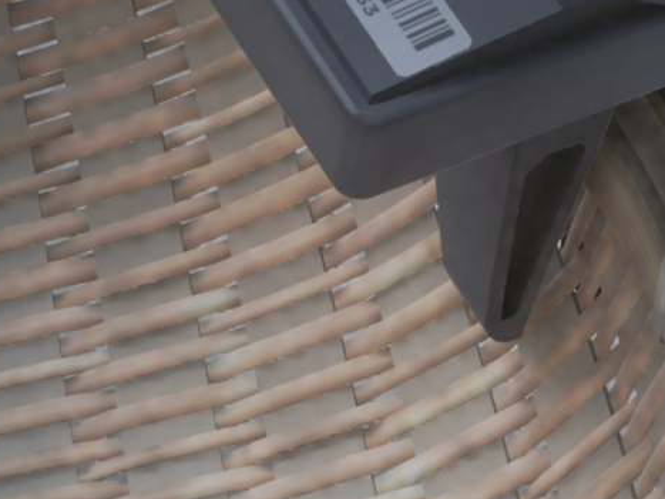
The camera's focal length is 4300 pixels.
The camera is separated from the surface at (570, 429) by 584 millimetres.
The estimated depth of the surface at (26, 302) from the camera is 627 millimetres.
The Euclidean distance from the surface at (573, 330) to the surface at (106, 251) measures 79 millimetres.
